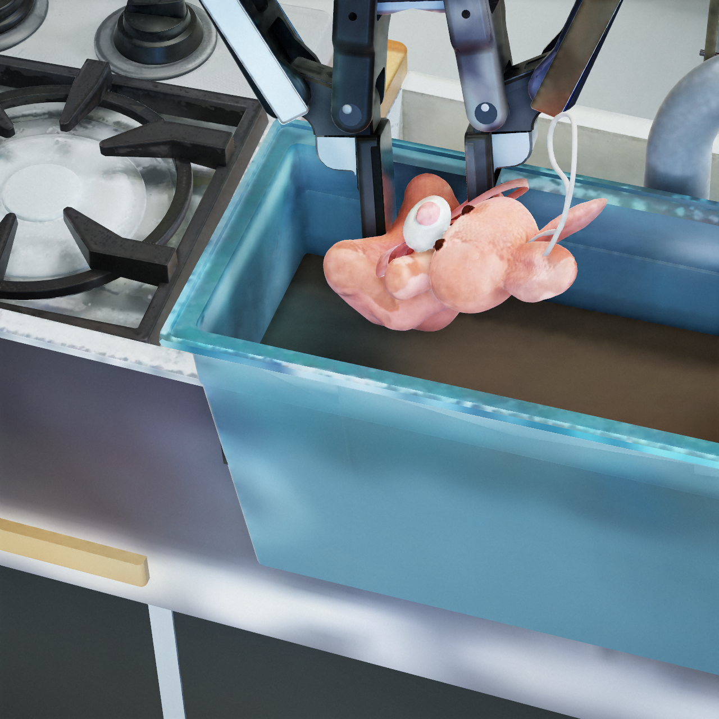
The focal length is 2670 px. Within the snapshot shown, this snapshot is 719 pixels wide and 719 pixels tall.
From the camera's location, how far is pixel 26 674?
40.74 inches

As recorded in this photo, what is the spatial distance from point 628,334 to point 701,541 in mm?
81

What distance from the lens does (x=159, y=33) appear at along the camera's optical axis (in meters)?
1.076

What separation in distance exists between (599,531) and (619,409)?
1.58 inches

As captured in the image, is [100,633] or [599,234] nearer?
[599,234]

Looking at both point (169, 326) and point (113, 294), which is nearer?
point (169, 326)

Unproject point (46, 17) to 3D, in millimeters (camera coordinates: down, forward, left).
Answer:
(-142, 1109, 130)

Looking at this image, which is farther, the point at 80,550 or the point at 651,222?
the point at 80,550

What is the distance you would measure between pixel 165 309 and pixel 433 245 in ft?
0.788

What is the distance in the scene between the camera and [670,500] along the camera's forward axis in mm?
757

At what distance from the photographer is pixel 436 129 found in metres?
1.123

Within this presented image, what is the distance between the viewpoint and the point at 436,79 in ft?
3.663

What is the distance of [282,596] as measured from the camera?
920 mm

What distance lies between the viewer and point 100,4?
1.113 metres

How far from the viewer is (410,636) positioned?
2.987ft

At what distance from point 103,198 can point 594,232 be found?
27.2cm

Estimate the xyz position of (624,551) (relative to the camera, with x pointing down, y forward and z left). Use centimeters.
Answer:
(5.7, 78.6, -7.8)
